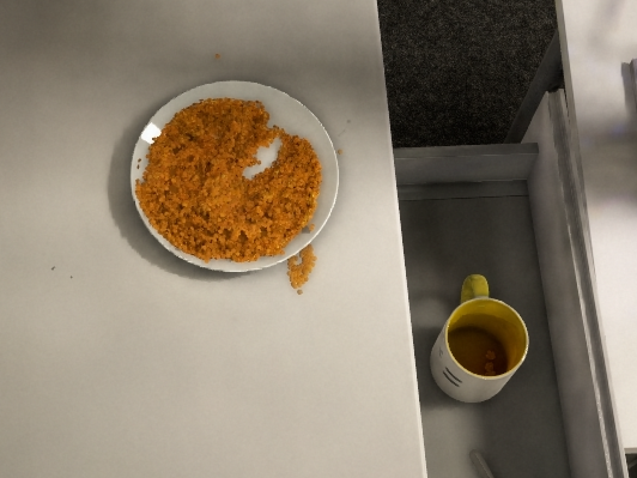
- What's the depth to the plate at [220, 118]?
A: 17.6 cm B: 118.4 cm C: 33.2 cm D: 62.7 cm
- B
- Work out how far the silver spoon at [475, 458] is from the camera's viewpoint.
A: 88.2 cm B: 129.1 cm
- B
- Point [231, 297] and point [528, 244]: which is further from the camera?
A: point [528, 244] B: point [231, 297]
- A
- How far does the silver spoon at [475, 458] sit from point [311, 449]?
A: 26.5 cm B: 44.4 cm
- A
- Please determine how far apart the plate at [220, 118] and point [231, 297] are.
A: 17.4 cm B: 33.4 cm
- A
